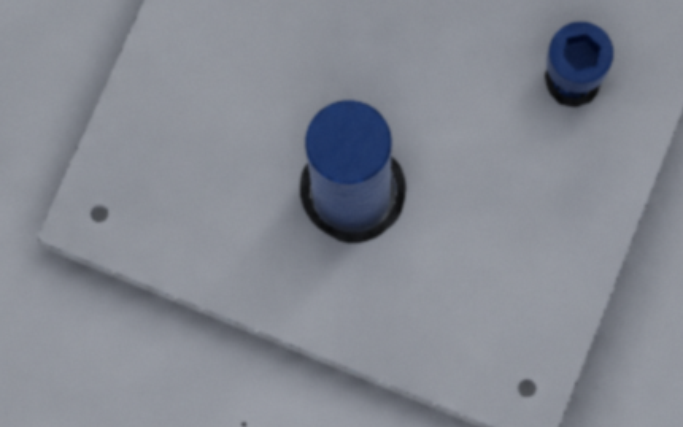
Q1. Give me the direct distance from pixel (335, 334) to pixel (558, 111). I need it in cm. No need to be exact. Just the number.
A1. 6

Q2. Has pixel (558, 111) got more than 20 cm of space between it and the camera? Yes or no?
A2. Yes.

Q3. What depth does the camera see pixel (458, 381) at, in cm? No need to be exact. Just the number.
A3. 38

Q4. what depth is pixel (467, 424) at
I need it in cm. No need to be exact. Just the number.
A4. 39

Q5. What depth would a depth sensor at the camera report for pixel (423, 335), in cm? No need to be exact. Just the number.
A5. 38

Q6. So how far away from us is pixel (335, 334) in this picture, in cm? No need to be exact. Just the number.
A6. 38

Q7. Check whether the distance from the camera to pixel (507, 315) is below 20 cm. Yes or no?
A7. No.

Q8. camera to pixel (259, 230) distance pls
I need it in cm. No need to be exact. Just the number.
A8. 39

